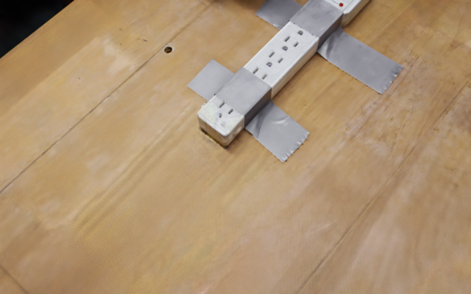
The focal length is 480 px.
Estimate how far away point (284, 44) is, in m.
0.554
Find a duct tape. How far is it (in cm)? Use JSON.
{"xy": [278, 142], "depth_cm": 53.1}
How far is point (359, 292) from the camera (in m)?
0.462
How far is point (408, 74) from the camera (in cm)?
56.2
